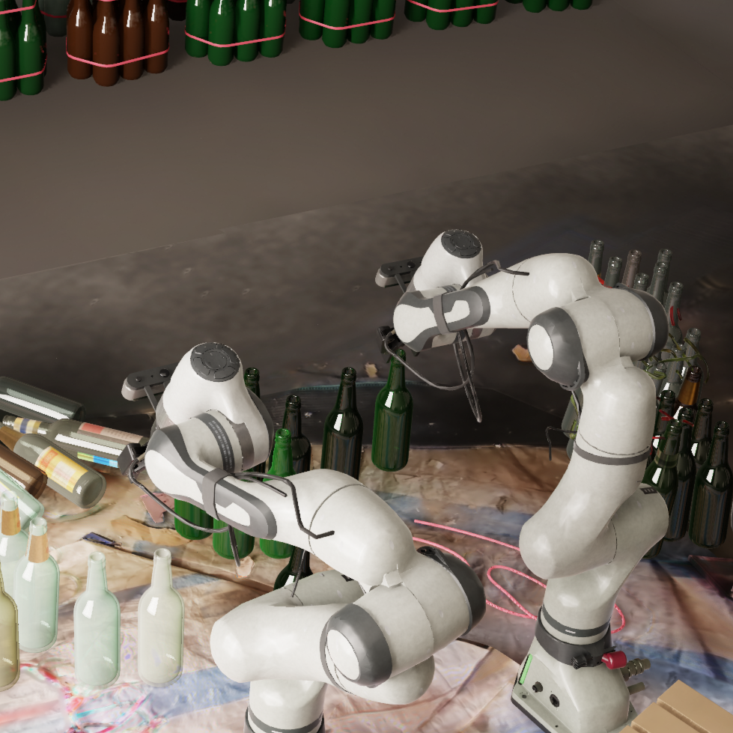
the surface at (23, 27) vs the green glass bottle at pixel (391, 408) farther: the surface at (23, 27)
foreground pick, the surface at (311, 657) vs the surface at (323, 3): the surface at (311, 657)
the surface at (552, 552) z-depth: 2.71 meters
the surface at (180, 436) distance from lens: 2.44 meters
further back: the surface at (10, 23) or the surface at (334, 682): the surface at (10, 23)
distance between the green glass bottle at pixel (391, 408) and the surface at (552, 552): 0.69 meters
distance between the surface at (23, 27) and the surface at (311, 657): 2.40 meters
